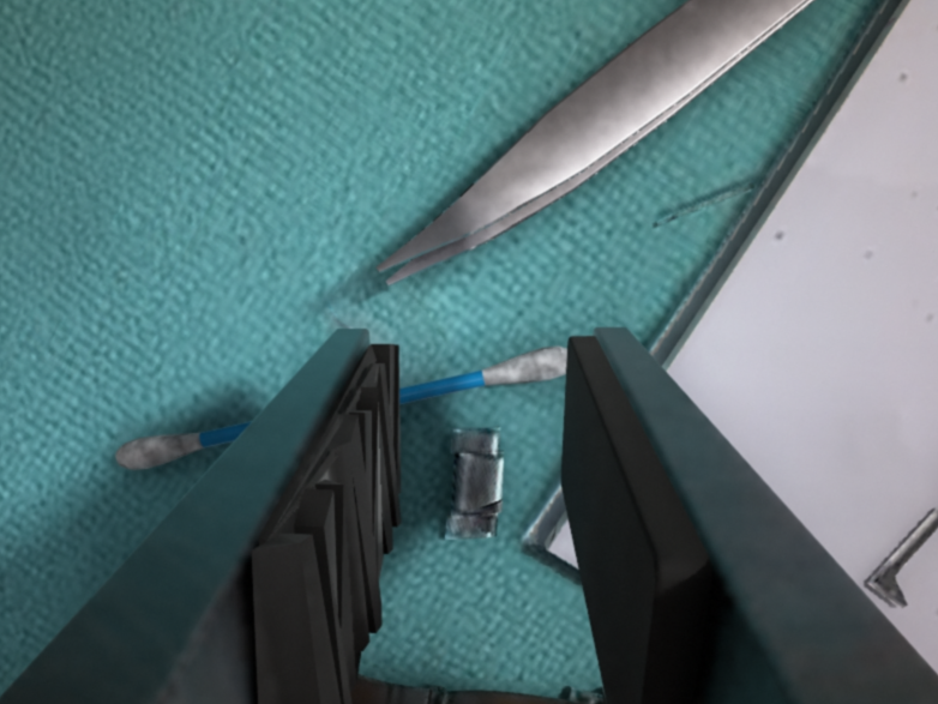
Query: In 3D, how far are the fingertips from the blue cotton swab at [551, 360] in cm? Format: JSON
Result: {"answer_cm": 3.0}
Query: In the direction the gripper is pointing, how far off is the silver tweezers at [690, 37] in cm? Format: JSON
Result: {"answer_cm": 3.8}
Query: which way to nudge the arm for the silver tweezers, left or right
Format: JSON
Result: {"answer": "right"}
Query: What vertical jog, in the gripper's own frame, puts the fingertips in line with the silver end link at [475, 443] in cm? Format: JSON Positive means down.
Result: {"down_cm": 1.5}
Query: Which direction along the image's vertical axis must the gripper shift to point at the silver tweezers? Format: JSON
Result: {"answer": "up"}
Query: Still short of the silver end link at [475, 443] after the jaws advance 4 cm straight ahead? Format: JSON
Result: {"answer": false}
